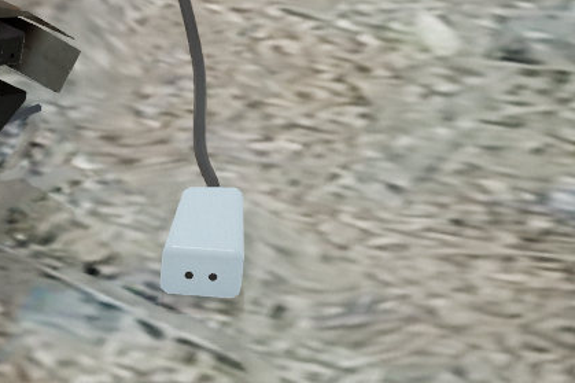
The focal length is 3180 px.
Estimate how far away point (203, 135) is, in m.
1.567
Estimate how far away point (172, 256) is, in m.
1.452
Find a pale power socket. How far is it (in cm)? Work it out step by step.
Position in the image: (196, 242)
Opposite edges: (167, 238), (244, 244)
Size in pixels = √((244 − 167)² + (244 − 238)²) = 77 px
Actual size ≈ 3.5 cm
Depth = focal length × actual size ÷ size in pixels = 3180 × 3.5 ÷ 77 = 144.5 cm
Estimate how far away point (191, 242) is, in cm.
145.6
